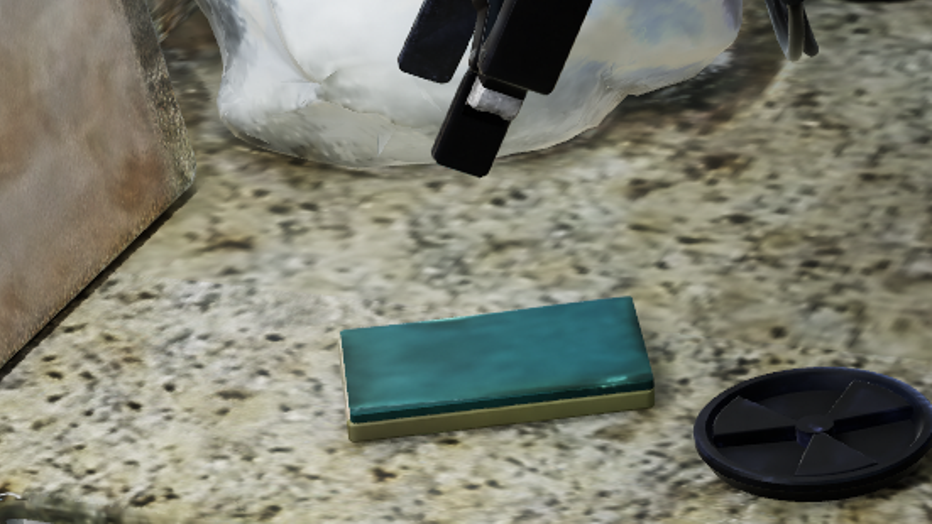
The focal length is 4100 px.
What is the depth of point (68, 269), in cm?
169.8
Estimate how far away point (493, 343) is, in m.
1.608
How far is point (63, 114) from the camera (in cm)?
170.5
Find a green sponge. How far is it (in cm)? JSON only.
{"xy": [575, 381], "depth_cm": 157.3}
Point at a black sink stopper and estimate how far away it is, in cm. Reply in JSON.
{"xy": [841, 409], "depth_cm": 153.9}
